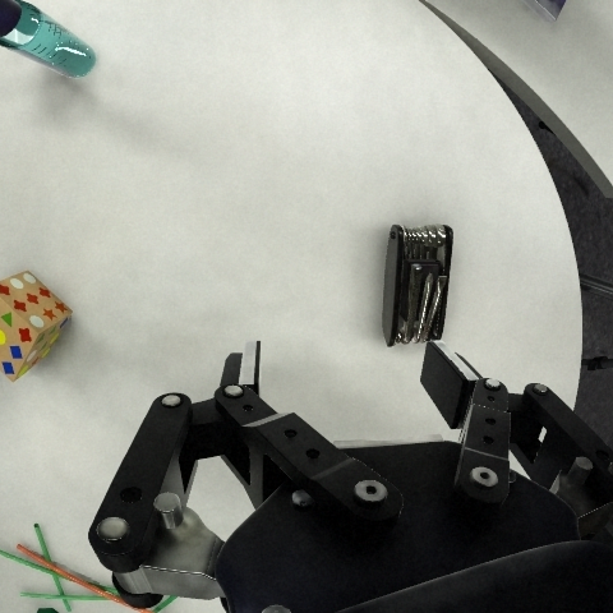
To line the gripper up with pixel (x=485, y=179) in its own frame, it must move 0.086 meters up.
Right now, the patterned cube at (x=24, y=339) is 0.208 meters from the gripper tips.
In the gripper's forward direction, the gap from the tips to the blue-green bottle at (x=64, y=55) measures 0.072 meters.
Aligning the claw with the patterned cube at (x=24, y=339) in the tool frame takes 0.200 meters left and 0.020 meters down.
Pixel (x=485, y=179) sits 0.244 meters from the camera.
